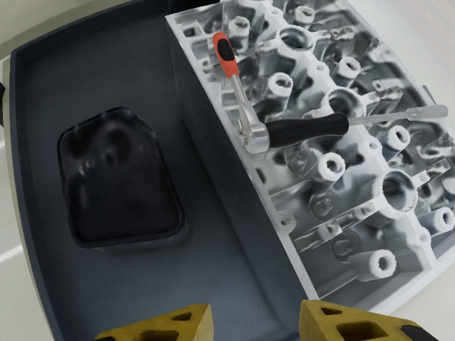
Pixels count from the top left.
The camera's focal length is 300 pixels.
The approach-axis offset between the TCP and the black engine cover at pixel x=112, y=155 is 24.0 centimeters.
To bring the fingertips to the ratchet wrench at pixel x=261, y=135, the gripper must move 0.8 centimeters to the right, 3.1 centimeters up and 13.5 centimeters forward.
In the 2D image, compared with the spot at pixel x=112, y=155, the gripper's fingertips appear lower.
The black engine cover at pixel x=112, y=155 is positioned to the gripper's left.
